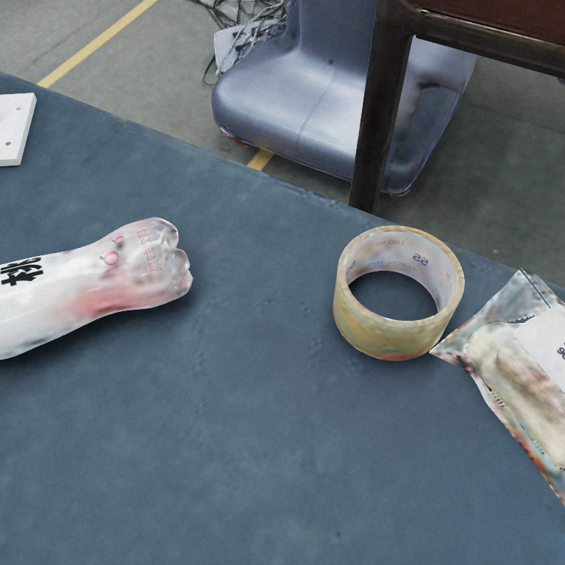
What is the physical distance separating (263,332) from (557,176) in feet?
4.733

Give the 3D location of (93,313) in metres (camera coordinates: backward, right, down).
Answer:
(-0.391, -0.139, 0.022)

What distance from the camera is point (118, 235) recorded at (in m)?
0.393

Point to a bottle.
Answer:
(89, 273)

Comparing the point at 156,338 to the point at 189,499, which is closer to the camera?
the point at 189,499

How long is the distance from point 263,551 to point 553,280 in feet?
4.109

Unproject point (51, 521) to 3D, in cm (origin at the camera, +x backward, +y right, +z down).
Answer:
(-34.5, -14.9, 15.5)

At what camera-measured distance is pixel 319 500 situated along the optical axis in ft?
1.152

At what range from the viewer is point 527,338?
0.370 meters

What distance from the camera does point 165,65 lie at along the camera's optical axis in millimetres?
1861

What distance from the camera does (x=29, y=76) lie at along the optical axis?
6.006 feet

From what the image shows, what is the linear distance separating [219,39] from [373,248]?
171.8 cm

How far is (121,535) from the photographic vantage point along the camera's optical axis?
1.116 ft

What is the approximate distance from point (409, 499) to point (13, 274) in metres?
0.310

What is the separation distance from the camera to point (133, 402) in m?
0.389

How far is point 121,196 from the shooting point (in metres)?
0.500

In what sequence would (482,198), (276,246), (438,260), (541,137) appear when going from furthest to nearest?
(541,137) → (482,198) → (276,246) → (438,260)

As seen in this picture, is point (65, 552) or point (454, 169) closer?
point (65, 552)
